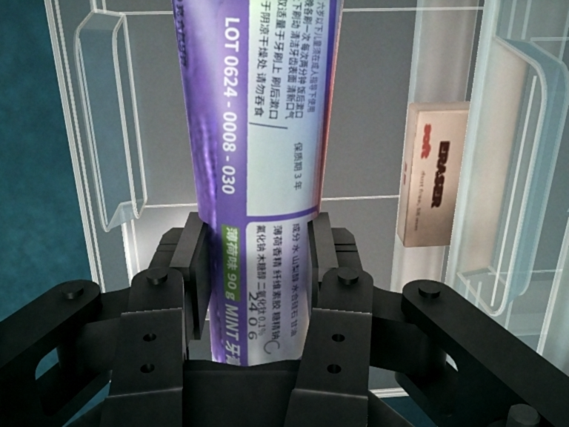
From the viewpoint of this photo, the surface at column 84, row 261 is 25.6 cm away.
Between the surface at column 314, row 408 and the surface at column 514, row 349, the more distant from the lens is the surface at column 514, row 349.
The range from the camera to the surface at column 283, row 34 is 15.5 cm.
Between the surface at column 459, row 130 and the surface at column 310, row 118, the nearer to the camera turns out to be the surface at column 310, row 118.
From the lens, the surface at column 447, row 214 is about 23.7 cm away.
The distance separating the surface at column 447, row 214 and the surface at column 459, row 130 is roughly 3.5 cm.
